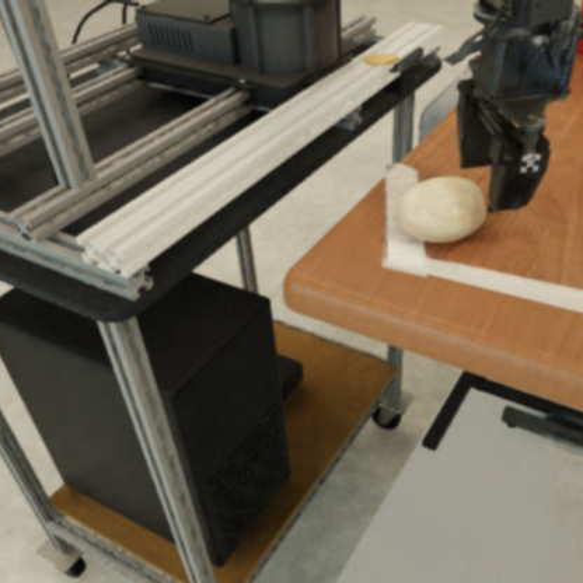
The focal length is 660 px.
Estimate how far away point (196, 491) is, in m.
0.68
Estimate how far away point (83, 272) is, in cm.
44.0
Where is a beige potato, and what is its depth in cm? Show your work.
Location: (450, 206)
Edges: (442, 176), (442, 242)
Apparent span = 242 − 176 = 66 px
True span ≈ 4.3 cm
Depth = focal length × true span / apparent span = 660 × 4.3 / 66 = 43.0 cm
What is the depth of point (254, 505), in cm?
80.5
